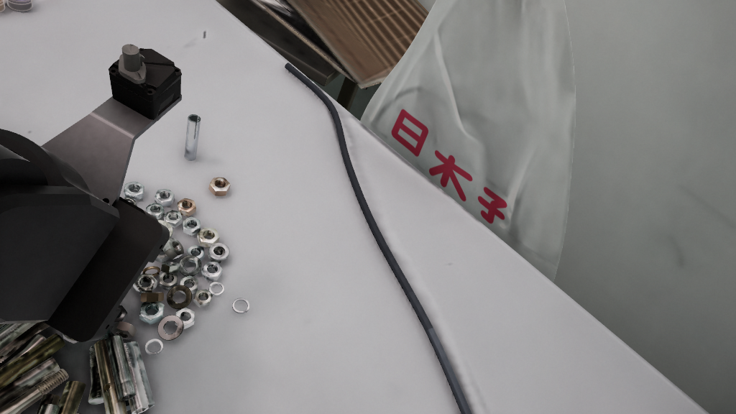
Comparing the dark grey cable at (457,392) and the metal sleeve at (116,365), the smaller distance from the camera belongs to the metal sleeve.
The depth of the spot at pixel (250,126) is 504 millimetres.
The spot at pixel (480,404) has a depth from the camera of 391 millimetres.
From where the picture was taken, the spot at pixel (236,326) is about 364 millimetres away.
